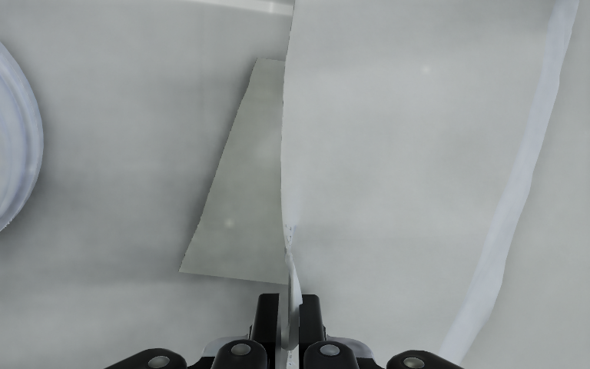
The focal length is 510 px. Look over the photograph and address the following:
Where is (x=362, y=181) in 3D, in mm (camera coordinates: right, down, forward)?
(20, -1, 153)

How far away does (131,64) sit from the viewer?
0.166m

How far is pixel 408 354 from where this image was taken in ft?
0.383

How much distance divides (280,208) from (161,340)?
74mm

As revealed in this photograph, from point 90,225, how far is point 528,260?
0.224 meters

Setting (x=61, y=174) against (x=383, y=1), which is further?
(x=61, y=174)

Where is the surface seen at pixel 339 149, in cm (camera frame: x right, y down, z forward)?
(1.3, -1.0, 14.5)

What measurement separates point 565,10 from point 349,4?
105mm

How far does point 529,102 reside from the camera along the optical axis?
0.164 meters

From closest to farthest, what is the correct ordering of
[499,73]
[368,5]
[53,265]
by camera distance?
[368,5] < [499,73] < [53,265]

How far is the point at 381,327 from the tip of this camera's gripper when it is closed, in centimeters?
4.0

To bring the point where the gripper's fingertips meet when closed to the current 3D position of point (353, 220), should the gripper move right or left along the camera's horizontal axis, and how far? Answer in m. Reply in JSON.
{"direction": "right", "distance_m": 0.020}

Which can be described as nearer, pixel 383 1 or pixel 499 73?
pixel 383 1

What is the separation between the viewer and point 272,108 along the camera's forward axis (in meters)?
0.187

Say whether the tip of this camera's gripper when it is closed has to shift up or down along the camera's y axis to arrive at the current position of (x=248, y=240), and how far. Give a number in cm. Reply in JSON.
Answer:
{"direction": "up", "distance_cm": 2.3}

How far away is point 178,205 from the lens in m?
0.190

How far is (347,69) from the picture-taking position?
139 millimetres

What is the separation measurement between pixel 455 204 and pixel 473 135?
0.081 feet

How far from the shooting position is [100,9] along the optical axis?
0.514 ft

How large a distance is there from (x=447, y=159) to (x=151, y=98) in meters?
0.100

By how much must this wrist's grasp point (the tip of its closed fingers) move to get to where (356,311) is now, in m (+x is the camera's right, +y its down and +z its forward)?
(0.024, -0.001, 0.011)

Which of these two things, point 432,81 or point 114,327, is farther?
point 114,327

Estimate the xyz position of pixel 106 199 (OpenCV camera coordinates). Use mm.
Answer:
(-67, 5, 179)

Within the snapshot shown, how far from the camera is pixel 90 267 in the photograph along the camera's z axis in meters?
0.186

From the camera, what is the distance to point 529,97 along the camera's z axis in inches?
6.42

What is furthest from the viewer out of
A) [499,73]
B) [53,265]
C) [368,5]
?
[53,265]

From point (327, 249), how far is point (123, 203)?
76mm
